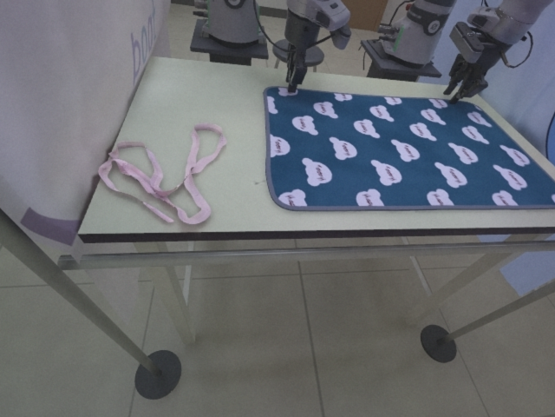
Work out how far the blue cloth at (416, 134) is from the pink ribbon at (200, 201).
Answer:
542 mm.
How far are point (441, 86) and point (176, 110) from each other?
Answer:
828 mm.
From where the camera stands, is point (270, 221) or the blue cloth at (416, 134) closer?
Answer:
Point (270, 221).
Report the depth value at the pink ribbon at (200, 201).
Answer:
457 mm.
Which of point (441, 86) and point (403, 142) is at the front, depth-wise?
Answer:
Point (403, 142).
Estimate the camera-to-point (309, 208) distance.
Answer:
473 mm.
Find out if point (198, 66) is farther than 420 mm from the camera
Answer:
Yes.
